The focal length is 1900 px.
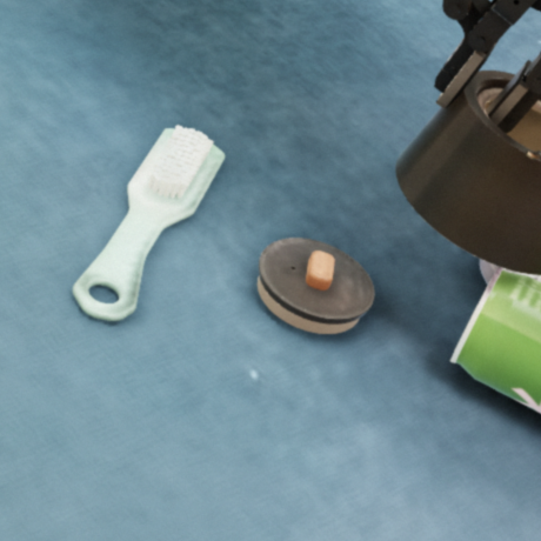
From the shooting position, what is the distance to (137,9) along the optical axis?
1075 millimetres

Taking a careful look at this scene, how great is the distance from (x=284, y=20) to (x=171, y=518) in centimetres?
42.0

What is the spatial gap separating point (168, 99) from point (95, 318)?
193mm

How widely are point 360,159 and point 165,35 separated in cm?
13.5

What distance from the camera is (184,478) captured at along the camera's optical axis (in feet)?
2.629

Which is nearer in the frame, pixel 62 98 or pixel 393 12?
pixel 62 98

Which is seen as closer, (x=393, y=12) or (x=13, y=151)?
(x=13, y=151)

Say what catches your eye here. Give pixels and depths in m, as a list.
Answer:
- kettle lid (320,274): 0.901 m
- light green brush (184,171): 0.945 m

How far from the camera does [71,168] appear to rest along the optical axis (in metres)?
0.942

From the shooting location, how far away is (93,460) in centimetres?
79.3

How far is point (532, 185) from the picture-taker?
2.814ft

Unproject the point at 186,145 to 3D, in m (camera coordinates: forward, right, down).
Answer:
(0.963, -0.043, -0.064)

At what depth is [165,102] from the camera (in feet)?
3.320

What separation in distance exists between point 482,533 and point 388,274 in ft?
0.557

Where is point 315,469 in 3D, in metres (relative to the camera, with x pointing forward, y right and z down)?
(0.830, 0.020, 0.087)

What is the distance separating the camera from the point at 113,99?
0.999m

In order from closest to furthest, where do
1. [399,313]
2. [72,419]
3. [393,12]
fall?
[72,419] → [399,313] → [393,12]

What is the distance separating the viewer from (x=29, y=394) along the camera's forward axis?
0.811m
